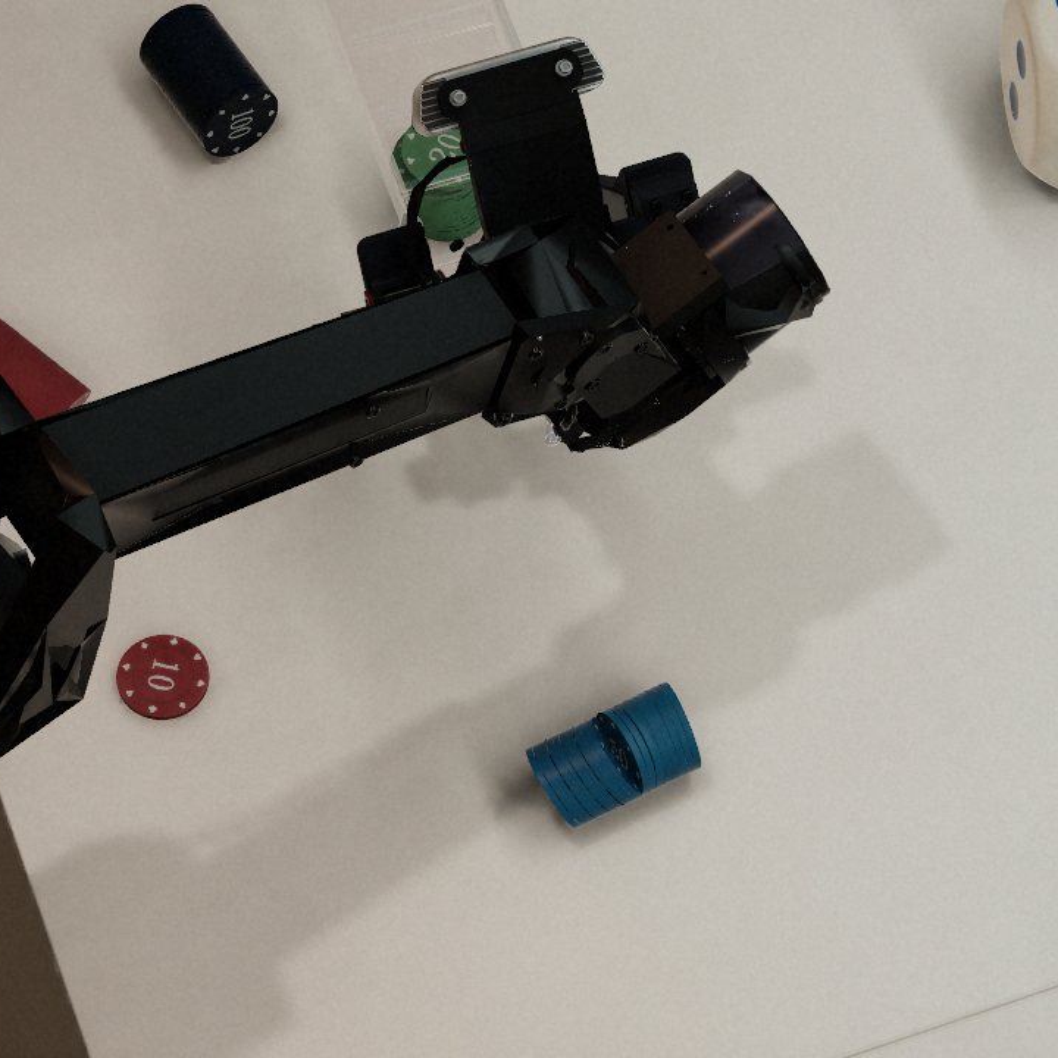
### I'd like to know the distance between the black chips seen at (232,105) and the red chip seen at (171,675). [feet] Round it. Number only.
1

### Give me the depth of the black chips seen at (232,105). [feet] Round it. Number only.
7

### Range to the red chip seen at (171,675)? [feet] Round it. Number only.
7

